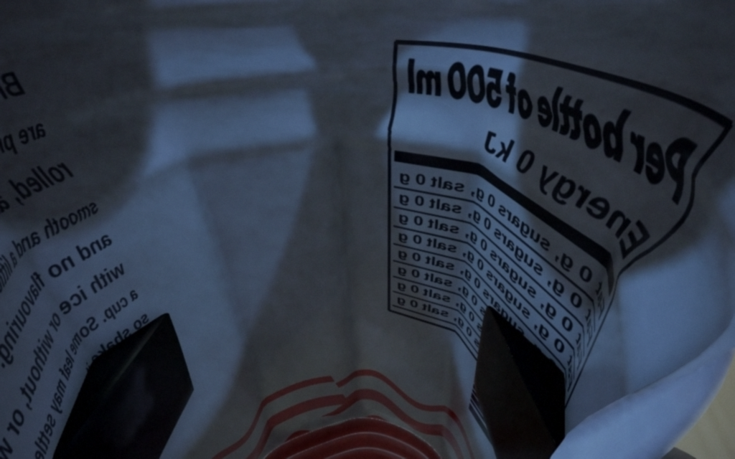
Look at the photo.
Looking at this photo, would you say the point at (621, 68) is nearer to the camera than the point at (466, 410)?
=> Yes
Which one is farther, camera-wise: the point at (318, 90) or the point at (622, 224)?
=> The point at (318, 90)
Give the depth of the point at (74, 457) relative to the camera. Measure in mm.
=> ~47 millimeters
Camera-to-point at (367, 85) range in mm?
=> ~68 millimeters
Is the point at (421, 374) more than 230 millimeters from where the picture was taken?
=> No
